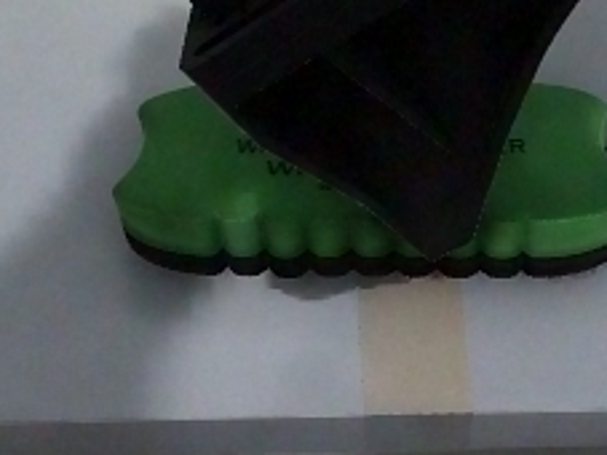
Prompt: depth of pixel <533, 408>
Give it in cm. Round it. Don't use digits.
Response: Twenty-one centimetres

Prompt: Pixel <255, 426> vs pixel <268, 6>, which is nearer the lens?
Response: Pixel <268, 6>

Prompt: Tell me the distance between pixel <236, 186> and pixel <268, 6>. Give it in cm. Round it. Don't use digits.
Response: Eight centimetres

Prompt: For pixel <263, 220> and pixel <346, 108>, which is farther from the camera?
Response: Pixel <263, 220>

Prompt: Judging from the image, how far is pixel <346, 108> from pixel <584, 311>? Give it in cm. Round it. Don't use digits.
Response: Eight centimetres

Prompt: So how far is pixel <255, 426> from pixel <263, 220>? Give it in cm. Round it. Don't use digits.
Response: Five centimetres

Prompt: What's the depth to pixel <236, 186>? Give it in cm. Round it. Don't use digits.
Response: Twenty-four centimetres

